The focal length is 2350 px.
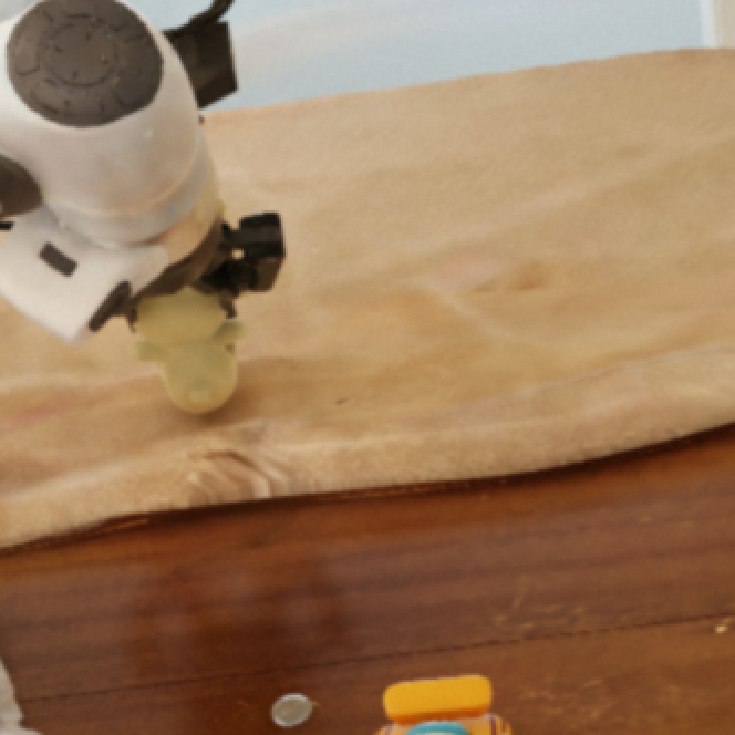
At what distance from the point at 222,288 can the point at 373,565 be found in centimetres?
19.4

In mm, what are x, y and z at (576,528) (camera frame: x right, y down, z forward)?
(114, 87, 1281)

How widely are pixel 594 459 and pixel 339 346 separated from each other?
0.224 m

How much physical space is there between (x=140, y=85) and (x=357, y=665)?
31.7 centimetres

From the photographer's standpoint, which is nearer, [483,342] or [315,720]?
[315,720]

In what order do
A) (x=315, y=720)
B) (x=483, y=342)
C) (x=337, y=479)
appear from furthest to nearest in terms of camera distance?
(x=483, y=342) > (x=337, y=479) > (x=315, y=720)

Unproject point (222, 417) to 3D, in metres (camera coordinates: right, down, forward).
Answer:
(-0.087, 0.030, 1.427)

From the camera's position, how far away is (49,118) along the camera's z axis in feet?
3.560

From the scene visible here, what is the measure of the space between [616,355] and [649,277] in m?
0.109

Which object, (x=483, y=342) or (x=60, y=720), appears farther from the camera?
(x=483, y=342)

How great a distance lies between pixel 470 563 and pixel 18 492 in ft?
0.883

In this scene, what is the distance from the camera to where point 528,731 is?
44.49 inches

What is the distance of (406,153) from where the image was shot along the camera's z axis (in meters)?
1.760

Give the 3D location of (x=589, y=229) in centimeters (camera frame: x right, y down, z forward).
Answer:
(15.2, -9.4, 159.6)

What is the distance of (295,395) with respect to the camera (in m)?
1.441

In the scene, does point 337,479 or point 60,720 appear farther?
point 337,479

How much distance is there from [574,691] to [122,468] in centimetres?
32.3

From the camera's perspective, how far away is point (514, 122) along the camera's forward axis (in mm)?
1783

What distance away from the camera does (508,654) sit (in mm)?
1188

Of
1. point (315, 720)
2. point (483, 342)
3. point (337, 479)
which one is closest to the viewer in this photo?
point (315, 720)

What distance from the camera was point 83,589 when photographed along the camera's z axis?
51.11 inches

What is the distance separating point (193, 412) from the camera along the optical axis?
1.434 meters

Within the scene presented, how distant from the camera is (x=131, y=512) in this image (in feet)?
4.400
